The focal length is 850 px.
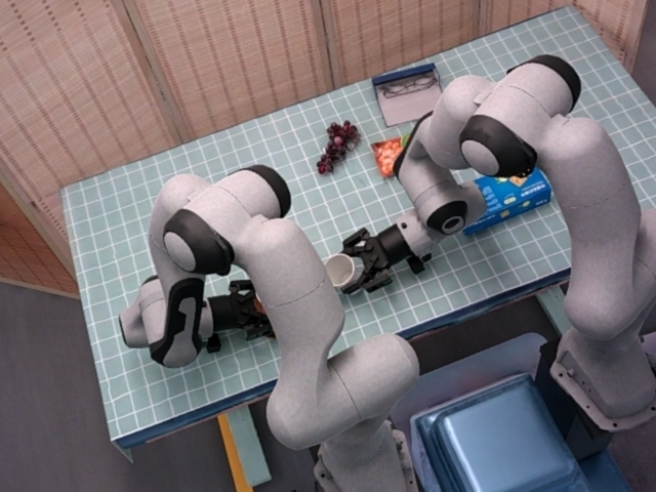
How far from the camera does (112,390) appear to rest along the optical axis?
176.9cm

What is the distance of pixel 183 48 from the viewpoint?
2220mm

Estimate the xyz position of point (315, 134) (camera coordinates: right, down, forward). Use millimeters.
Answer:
(-31, -270, 2062)

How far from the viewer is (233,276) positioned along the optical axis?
1.88 metres

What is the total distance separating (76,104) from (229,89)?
443 mm

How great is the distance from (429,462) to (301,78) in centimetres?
121.8

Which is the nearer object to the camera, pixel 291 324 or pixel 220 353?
pixel 291 324

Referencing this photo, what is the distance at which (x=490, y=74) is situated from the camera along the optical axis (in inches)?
82.63

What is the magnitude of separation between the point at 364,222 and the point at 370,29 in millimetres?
745

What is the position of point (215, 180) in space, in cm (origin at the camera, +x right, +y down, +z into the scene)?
(-26.8, -15.6, 202.2)

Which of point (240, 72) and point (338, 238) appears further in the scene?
point (240, 72)

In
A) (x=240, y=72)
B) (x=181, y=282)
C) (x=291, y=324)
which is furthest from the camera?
(x=240, y=72)

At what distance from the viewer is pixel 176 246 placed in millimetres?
1226

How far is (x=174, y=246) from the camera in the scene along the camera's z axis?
4.029ft

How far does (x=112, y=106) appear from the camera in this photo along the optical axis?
2223 millimetres

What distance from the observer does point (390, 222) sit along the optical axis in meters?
1.91

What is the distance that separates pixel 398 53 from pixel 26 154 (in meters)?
1.10

